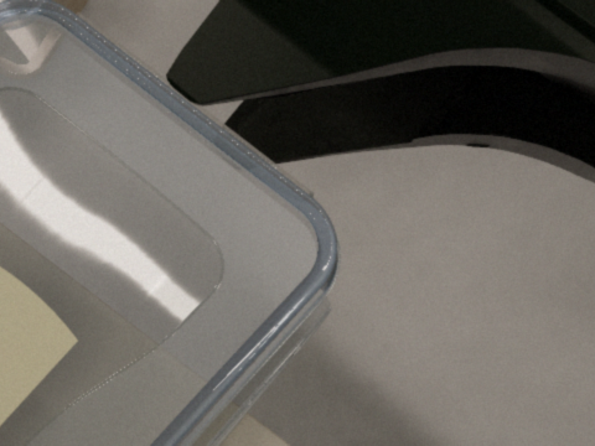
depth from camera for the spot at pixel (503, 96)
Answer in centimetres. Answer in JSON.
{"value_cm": 40.2}

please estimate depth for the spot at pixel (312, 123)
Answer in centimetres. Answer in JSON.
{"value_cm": 40.4}

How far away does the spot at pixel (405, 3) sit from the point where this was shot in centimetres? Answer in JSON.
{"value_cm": 32.3}

